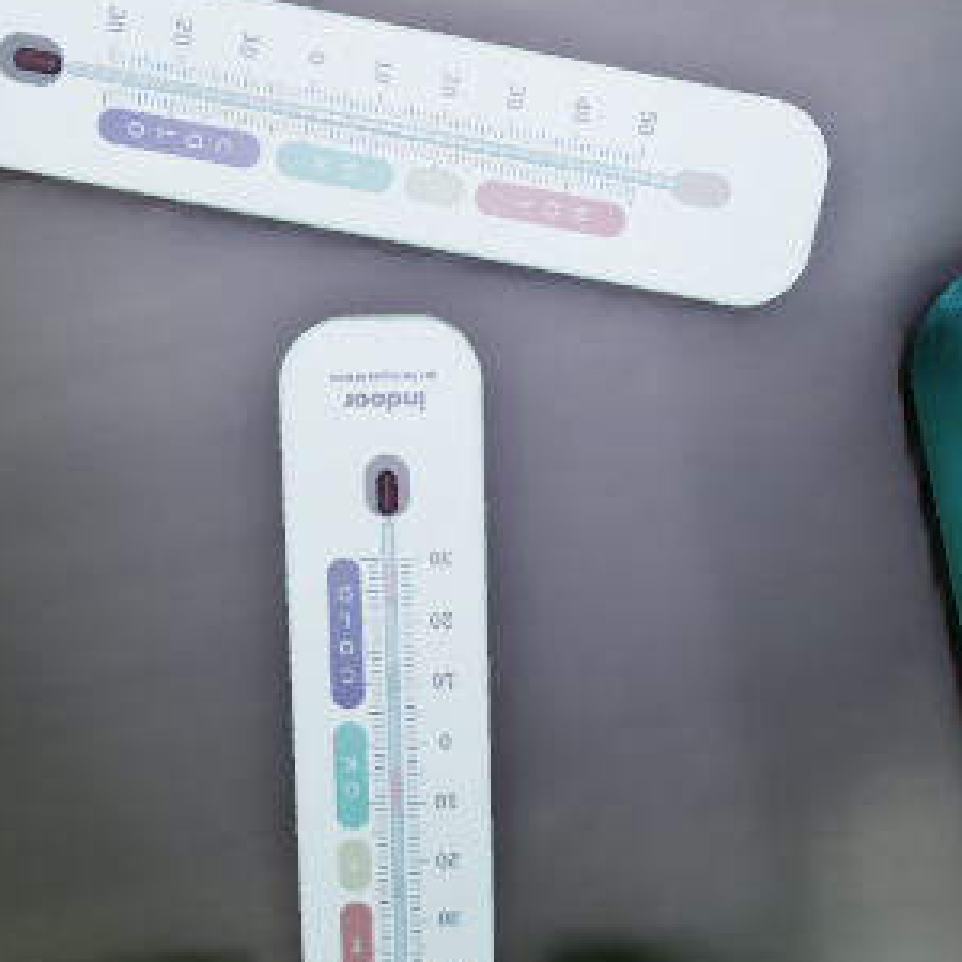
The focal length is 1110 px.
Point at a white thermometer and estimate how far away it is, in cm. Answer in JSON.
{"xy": [357, 575], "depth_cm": 17.1}
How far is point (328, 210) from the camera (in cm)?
16.5
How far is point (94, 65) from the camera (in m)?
0.162
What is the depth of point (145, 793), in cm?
18.5
